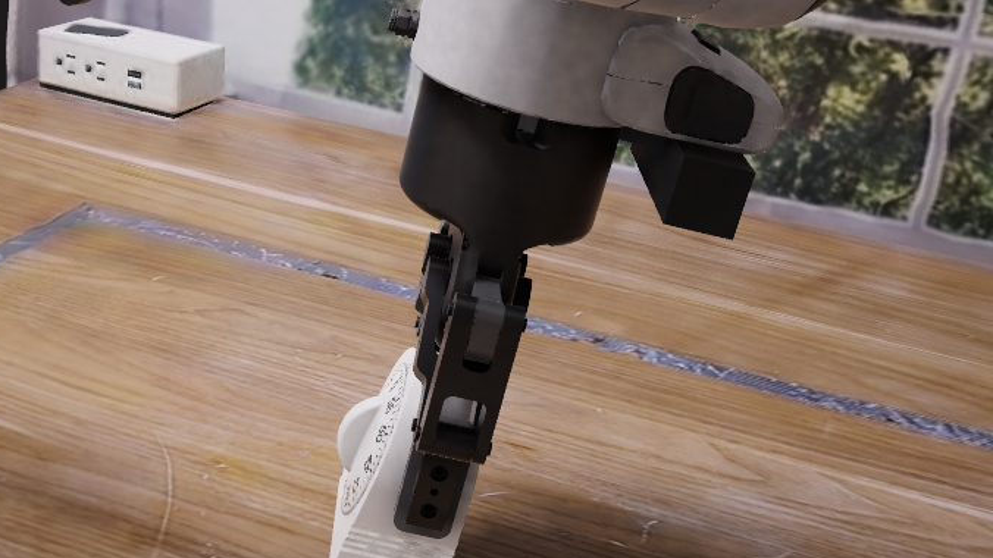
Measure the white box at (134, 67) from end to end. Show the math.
True size ≈ 15.6 cm
Endpoints: (36, 47), (224, 87)
Apparent size = √((224 − 36)² + (87 − 47)²) = 192 px
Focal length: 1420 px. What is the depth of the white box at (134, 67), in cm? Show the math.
Distance = focal length × true size / apparent size = 1420 × 15.6 / 192 = 115.4 cm
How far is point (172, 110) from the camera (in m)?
1.129
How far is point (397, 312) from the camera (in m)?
0.840
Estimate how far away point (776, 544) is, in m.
0.647
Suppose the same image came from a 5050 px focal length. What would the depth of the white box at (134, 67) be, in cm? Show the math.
Distance = focal length × true size / apparent size = 5050 × 15.6 / 192 = 410.3 cm
